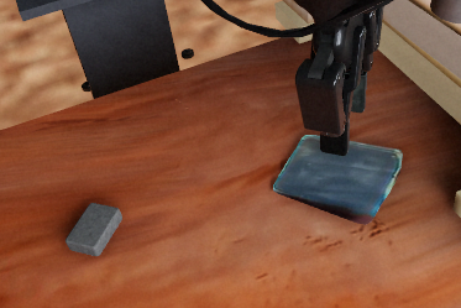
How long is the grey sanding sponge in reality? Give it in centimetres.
Approx. 4.3 centimetres
